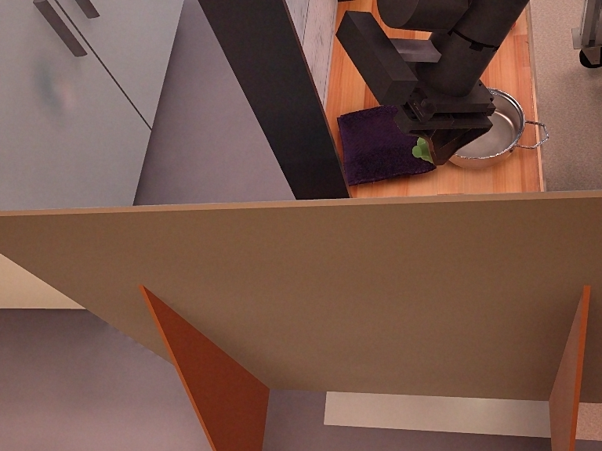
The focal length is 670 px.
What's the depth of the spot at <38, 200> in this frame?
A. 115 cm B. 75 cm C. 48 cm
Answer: A. 115 cm
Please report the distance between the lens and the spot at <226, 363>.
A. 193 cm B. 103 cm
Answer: B. 103 cm
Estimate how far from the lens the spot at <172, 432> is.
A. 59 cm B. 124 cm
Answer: B. 124 cm
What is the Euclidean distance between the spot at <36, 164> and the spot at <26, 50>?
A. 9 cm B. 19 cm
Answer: B. 19 cm
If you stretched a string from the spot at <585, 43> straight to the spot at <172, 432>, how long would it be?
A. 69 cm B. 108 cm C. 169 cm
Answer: B. 108 cm
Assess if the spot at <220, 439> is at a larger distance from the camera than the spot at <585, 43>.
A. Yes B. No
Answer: B. No
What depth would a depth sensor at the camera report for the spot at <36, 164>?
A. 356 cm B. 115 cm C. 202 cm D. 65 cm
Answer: B. 115 cm
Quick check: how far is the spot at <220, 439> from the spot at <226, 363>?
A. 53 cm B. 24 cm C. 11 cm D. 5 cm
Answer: C. 11 cm
